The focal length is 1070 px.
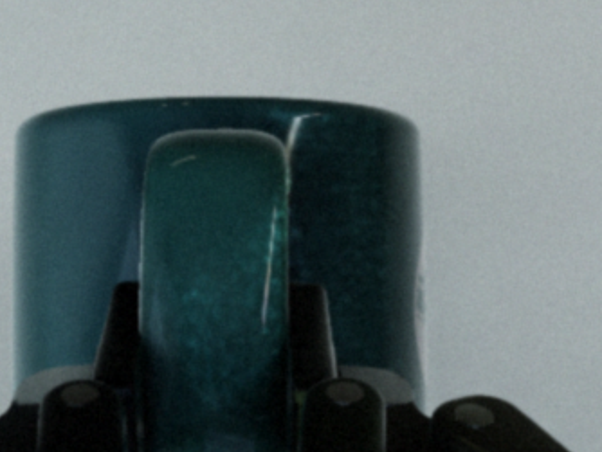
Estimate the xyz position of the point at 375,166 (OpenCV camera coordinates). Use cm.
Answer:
(1.6, -1.2, 22.6)

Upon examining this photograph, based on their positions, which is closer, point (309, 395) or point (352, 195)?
point (309, 395)

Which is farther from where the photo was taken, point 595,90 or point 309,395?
point 595,90

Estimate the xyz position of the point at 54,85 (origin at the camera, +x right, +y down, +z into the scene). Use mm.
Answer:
(-86, -49, 369)

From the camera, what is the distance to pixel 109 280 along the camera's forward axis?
0.213 meters

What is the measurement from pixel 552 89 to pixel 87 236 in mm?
215

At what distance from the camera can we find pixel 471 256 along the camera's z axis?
1.143 feet

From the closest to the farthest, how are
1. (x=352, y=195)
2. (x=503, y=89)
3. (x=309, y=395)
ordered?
1. (x=309, y=395)
2. (x=352, y=195)
3. (x=503, y=89)

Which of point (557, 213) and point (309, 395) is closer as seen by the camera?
point (309, 395)

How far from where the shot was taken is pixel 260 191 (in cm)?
17.8

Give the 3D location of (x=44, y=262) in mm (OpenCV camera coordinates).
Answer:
(-55, 8, 224)

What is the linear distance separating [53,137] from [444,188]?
16.9cm

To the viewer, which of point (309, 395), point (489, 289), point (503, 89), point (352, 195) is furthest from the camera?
point (503, 89)

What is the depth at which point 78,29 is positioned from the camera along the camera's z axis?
380 mm

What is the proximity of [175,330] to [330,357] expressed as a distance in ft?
0.084

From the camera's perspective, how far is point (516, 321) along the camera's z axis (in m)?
0.339

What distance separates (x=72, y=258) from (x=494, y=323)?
16.4cm

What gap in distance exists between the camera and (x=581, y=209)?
0.358 metres

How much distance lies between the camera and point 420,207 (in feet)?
0.805

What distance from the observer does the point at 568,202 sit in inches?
14.13

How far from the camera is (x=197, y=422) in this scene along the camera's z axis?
0.572 feet

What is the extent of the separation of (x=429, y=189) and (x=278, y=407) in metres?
0.193
